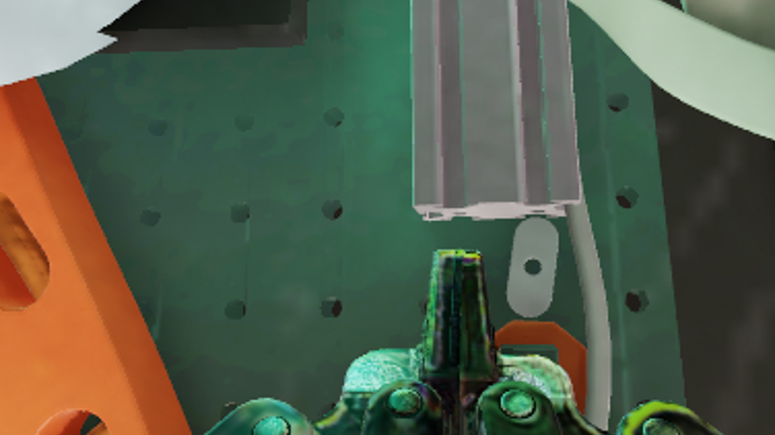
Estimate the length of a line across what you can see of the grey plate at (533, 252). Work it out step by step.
True span ≈ 2.5 cm
Opposite edges: (526, 317), (538, 216)
Span in pixels = √((538 − 526)² + (317 − 216)²) = 102 px
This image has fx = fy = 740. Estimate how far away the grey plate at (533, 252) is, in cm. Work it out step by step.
Depth = focal length × true span / span in pixels = 740 × 2.5 / 102 = 18.1 cm
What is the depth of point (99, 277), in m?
0.188
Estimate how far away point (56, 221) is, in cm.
18.7
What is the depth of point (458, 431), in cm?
12.4
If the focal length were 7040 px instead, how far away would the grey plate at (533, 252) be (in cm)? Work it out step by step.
Depth = focal length × true span / span in pixels = 7040 × 2.5 / 102 = 172.5 cm
